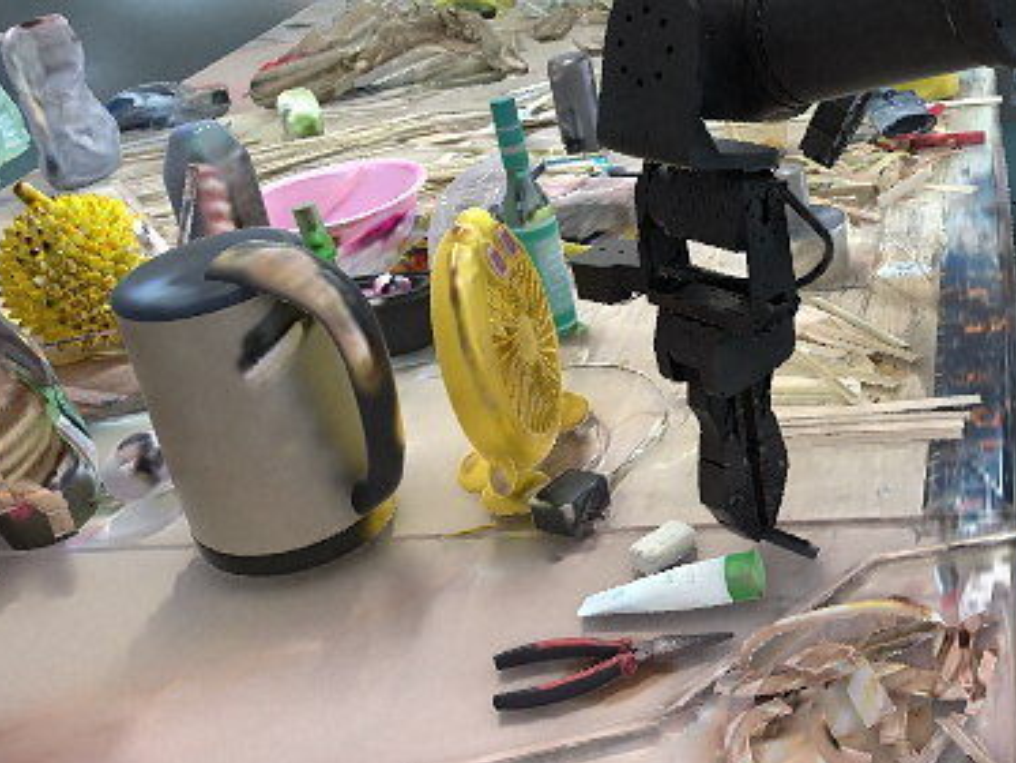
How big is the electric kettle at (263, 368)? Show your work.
Physical size: about 26.2 cm
Edges: (216, 234), (330, 561)
Apparent size = sqrt((330 - 216)^2 + (561 - 234)^2) = 346 px
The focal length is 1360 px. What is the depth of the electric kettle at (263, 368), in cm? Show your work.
Distance from the camera = focal length * physical size / apparent size = 1360 * 26.2 / 346 = 103.0 cm
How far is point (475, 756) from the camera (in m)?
0.836
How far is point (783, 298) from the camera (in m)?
0.849
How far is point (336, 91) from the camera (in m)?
2.357
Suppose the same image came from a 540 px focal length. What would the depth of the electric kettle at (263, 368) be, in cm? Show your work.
Distance from the camera = focal length * physical size / apparent size = 540 * 26.2 / 346 = 40.9 cm
